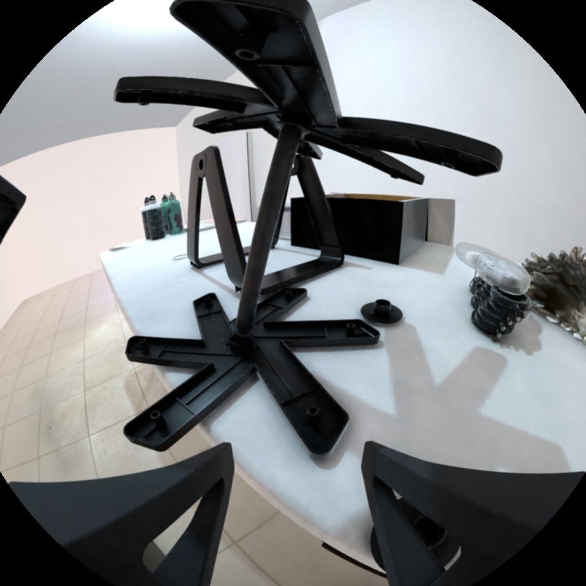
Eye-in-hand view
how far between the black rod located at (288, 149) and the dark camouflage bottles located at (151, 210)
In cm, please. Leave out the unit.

99.0

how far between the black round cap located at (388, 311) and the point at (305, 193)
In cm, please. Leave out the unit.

31.1

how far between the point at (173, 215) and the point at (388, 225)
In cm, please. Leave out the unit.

93.9

